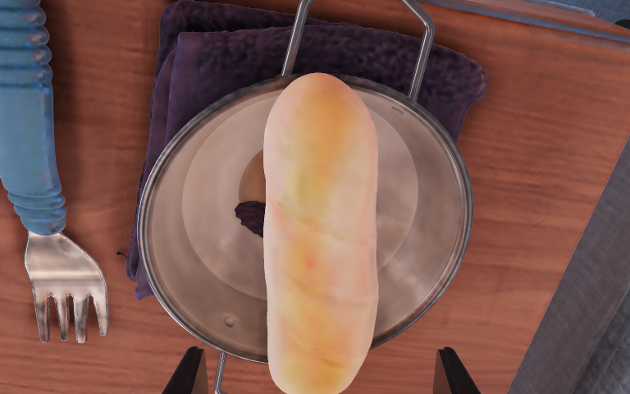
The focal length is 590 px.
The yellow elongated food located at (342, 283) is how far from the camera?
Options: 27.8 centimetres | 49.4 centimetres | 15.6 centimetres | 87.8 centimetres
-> 15.6 centimetres
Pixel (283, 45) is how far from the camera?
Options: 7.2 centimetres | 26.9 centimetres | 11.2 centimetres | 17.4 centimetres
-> 17.4 centimetres
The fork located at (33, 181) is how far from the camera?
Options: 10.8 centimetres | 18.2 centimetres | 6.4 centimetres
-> 18.2 centimetres
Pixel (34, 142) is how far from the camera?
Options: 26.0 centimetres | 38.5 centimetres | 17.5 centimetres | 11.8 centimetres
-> 17.5 centimetres
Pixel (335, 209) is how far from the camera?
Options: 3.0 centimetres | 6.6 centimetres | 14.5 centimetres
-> 14.5 centimetres
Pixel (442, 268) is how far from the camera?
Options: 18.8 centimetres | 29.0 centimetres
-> 18.8 centimetres
